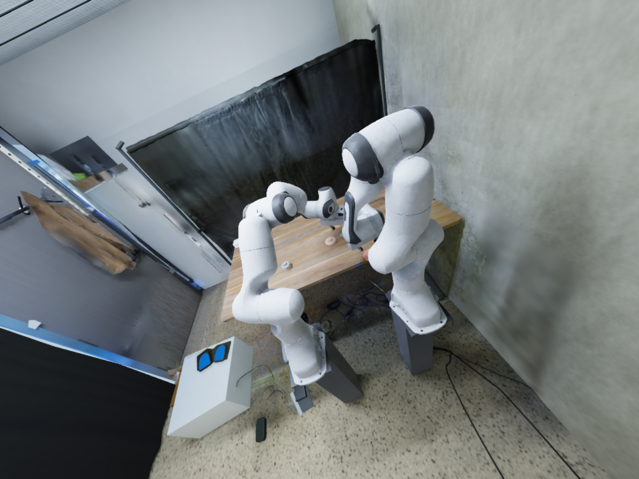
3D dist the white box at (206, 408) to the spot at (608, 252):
2.13 m.
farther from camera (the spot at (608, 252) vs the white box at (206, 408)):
The white box at (206, 408).
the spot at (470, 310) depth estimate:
1.39 m.
